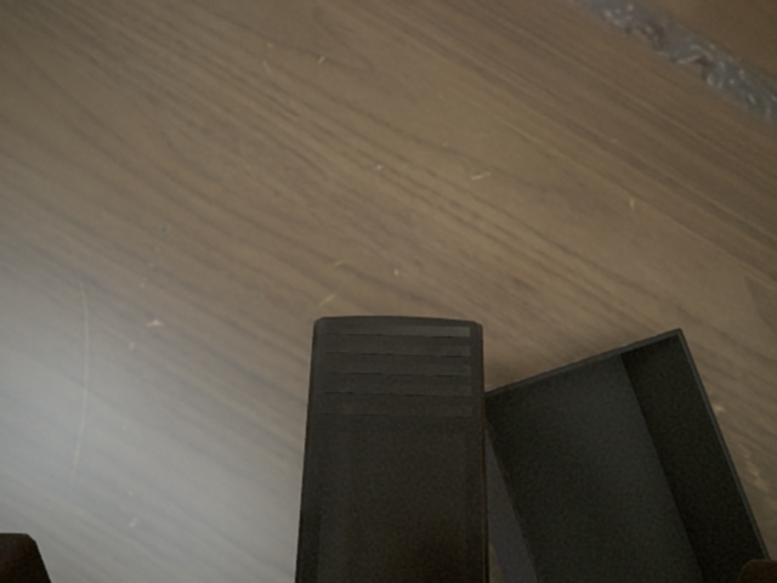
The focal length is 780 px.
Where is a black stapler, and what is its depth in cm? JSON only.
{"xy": [373, 490], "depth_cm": 15.8}
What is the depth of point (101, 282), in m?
0.301
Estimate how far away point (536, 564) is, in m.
0.248
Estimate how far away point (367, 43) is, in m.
0.334
